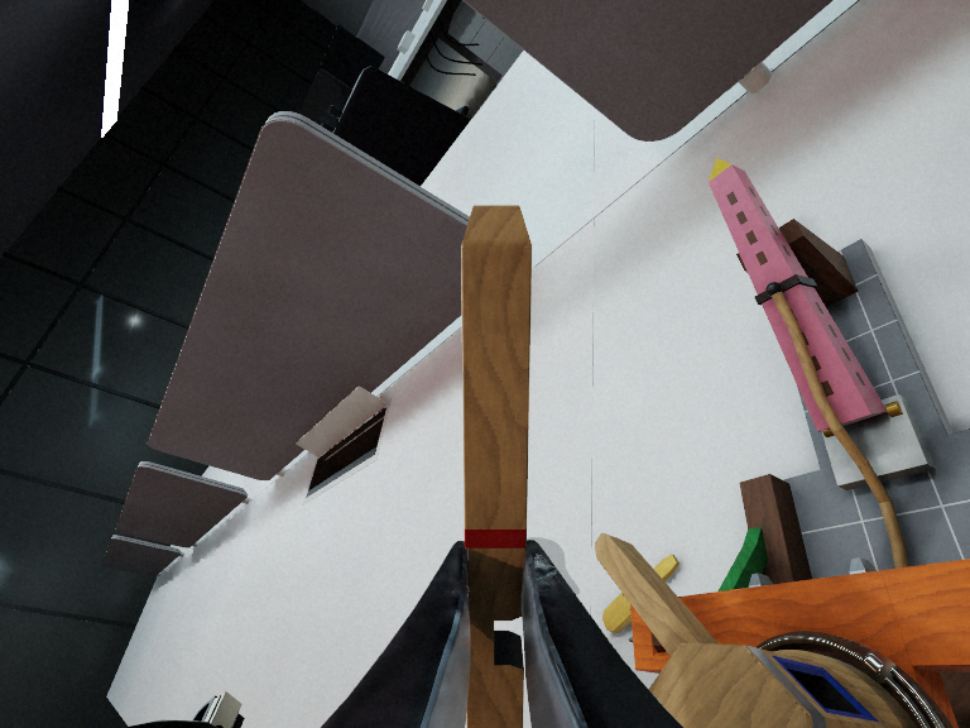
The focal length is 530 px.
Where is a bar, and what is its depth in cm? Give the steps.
Position in the image: (485, 453)
Endpoints: (463, 466), (527, 466)
Size in the image = 527 - 463 = 64 px
Physical size: about 1.2 cm
Depth = focal length * physical size / size in the image = 530 * 1.2 / 64 = 9.9 cm
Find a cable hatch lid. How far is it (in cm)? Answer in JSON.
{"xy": [350, 416], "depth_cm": 102.7}
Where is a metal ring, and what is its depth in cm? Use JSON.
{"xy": [879, 662], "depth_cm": 13.4}
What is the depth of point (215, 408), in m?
1.140
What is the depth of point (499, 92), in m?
1.159
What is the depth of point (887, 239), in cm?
30.8
